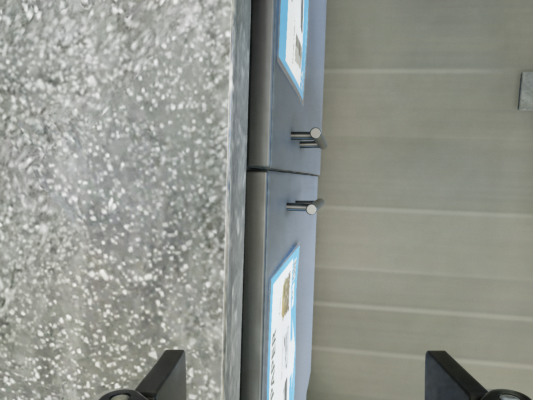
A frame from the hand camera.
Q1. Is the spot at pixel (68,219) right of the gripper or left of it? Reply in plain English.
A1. Relative to the gripper, the spot at pixel (68,219) is on the left.

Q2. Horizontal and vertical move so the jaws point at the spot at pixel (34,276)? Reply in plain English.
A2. Along its own axes, the gripper should go toward the spot at pixel (34,276) by 12.9cm to the left and 2.5cm up.

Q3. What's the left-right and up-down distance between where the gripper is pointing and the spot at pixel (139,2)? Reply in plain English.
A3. Aiming the tool tip at the spot at pixel (139,2) without moving forward requires 7.3cm to the left and 15.1cm up.

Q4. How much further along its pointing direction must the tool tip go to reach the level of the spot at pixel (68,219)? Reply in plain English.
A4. The forward offset of the spot at pixel (68,219) from the gripper's fingertips along the gripper's axis is 4.5cm.

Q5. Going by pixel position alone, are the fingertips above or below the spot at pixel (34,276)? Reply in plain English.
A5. The fingertips appear below the spot at pixel (34,276) in the frame.

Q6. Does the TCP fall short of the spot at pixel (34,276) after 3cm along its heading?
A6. Yep.

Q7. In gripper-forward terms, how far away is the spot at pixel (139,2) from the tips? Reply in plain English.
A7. The along-axis distance from the fingertips to the spot at pixel (139,2) works out to 3.7cm.

